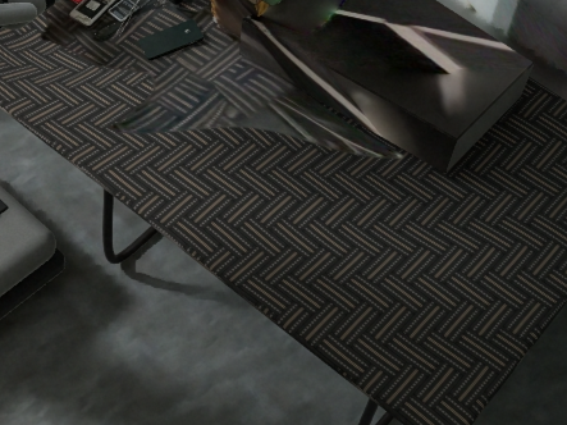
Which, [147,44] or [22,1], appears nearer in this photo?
[22,1]

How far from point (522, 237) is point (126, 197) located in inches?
33.51

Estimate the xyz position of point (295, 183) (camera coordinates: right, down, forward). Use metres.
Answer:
(0.025, -0.063, 2.346)

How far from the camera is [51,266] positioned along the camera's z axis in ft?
8.314

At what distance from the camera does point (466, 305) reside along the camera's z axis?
7.211ft

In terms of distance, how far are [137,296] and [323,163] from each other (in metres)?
0.593

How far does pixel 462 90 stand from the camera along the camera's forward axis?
236.8 centimetres

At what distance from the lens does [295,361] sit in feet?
8.430

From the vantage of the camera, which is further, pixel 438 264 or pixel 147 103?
pixel 147 103

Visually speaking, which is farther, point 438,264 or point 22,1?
point 438,264

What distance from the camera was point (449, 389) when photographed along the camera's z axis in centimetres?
208.1

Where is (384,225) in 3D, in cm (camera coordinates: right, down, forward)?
(21.7, 2.9, 231.2)

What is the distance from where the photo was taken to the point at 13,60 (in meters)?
2.538

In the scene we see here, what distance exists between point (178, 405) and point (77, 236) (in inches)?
20.79

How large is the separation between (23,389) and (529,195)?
4.018ft

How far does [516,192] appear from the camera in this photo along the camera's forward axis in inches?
93.84

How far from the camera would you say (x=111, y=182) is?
2290mm
